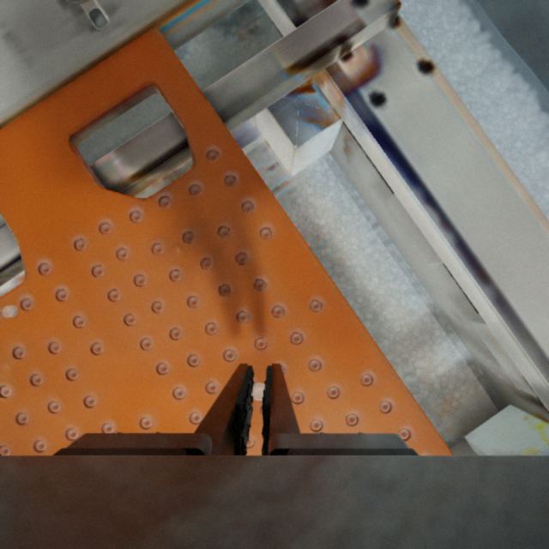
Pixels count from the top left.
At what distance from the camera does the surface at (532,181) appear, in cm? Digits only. 33.4
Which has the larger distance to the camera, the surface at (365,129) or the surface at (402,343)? surface at (402,343)
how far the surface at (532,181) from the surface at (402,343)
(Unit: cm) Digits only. 21.5
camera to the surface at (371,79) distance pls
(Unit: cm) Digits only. 21.9
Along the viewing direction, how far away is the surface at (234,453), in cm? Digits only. 10.0
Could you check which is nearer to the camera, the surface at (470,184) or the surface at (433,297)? surface at (470,184)
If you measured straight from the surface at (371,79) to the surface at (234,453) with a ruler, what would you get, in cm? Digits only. 23.7
